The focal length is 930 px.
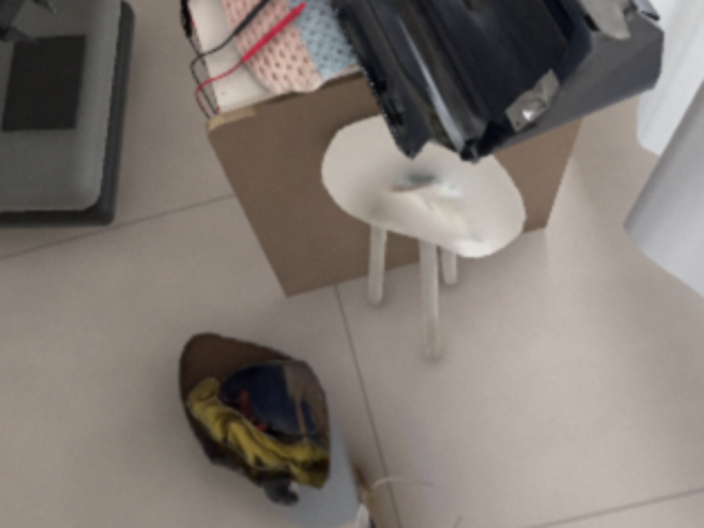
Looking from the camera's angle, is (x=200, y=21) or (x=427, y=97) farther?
(x=200, y=21)

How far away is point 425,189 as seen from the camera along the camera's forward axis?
1.11 meters

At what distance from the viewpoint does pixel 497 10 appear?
1.02 m

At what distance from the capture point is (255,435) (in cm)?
156.9

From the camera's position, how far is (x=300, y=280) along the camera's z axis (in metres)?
1.66

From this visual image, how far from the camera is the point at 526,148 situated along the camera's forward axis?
53.90 inches

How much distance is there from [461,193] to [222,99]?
296mm

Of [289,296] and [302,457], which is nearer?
[302,457]

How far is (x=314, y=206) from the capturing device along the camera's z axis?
136.0 cm

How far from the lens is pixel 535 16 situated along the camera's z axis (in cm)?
101.3

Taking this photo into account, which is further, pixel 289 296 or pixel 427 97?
pixel 289 296

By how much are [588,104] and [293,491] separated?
87.0cm

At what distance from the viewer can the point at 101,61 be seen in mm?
1708

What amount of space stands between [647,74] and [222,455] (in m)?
0.95

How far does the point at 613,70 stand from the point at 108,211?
1.06 meters

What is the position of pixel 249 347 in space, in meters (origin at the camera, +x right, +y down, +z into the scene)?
(-0.180, 0.146, 1.639)

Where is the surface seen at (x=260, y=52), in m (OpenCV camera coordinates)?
(-0.103, -0.240, 1.042)
